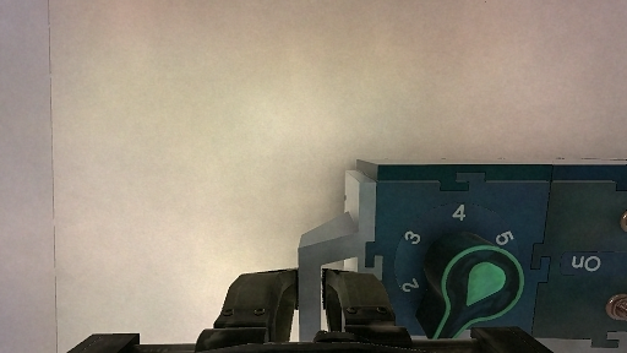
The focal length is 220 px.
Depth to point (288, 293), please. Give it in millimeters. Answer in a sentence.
Point (288, 293) appears at a camera distance of 142mm.
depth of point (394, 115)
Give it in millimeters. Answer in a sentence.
Measured from the camera, point (394, 115) is 216mm away.
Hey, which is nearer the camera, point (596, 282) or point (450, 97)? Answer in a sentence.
The nearer to the camera, of point (596, 282) and point (450, 97), is point (596, 282).
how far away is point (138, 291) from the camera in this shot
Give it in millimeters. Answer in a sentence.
The distance between the lens and point (138, 291) is 263mm.
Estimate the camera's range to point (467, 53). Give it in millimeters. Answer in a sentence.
The camera sees point (467, 53) at a depth of 204mm.
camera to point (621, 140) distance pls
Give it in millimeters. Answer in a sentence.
The scene depth at point (621, 140) is 202mm.
